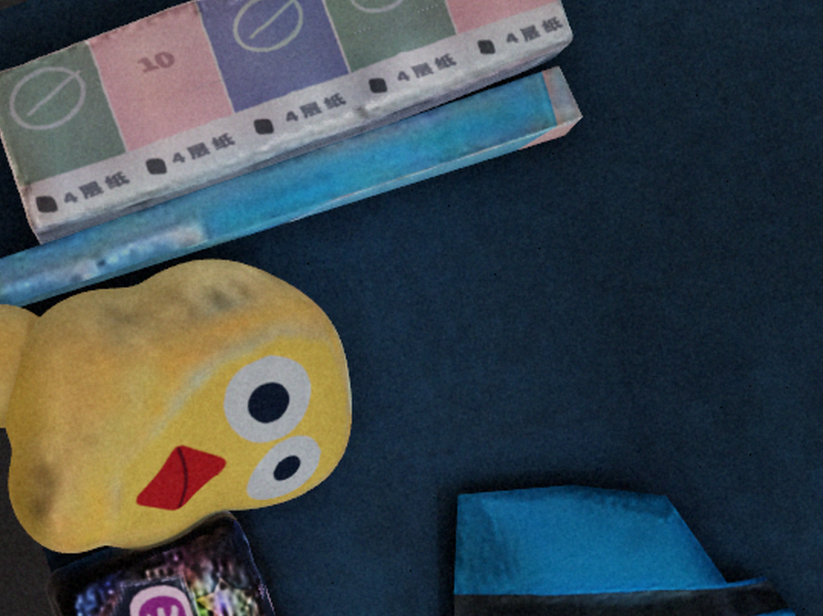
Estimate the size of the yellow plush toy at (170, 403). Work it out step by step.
Actual size ≈ 15.2 cm
Edge pixels: (9, 439), (347, 365)
Size in pixels = √((347 - 9)² + (439 - 365)²) = 346 px
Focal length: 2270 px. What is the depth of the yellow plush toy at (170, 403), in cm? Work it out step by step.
Depth = focal length × actual size / size in pixels = 2270 × 15.2 / 346 = 99.7 cm
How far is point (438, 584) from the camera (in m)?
1.068
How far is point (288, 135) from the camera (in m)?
1.035
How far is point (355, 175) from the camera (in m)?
1.042
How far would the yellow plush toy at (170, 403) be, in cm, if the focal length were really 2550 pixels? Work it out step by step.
Depth = focal length × actual size / size in pixels = 2550 × 15.2 / 346 = 112.0 cm
